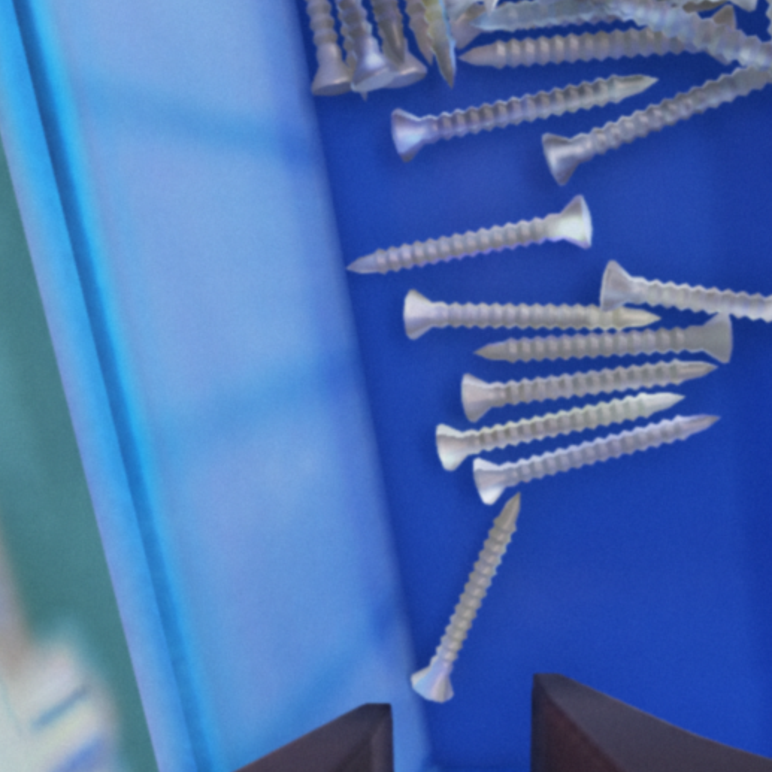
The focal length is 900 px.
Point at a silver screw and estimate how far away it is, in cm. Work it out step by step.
Location: (430, 689)
Endpoints: (425, 698), (515, 526)
Size in pixels = √((515 − 425)² + (698 − 526)²) = 194 px
Actual size ≈ 2.5 cm
Distance = focal length × actual size ÷ size in pixels = 900 × 2.5 ÷ 194 = 11.6 cm
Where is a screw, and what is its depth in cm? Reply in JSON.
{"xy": [635, 126], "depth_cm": 9.7}
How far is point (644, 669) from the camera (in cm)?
11.4
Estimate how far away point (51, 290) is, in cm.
6.4
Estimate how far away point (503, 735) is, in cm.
12.0
